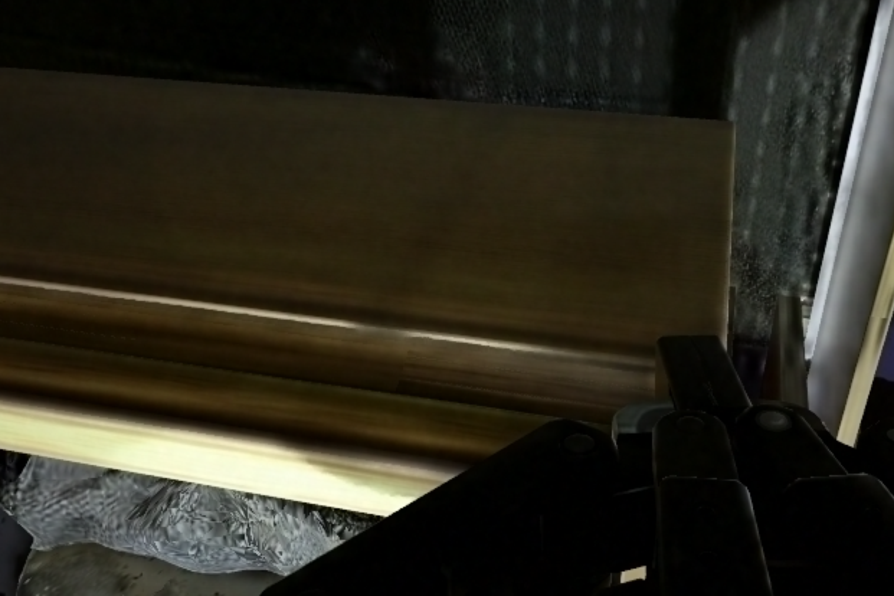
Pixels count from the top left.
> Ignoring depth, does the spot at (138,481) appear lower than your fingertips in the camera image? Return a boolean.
true
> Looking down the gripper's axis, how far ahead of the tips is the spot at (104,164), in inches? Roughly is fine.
about 5in
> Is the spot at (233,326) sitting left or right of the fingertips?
left
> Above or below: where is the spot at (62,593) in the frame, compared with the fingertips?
below
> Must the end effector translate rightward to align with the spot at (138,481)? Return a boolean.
false
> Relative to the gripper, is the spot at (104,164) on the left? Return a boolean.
true
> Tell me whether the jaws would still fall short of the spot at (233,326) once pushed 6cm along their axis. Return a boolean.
false
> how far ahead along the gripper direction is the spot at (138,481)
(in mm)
about 193mm
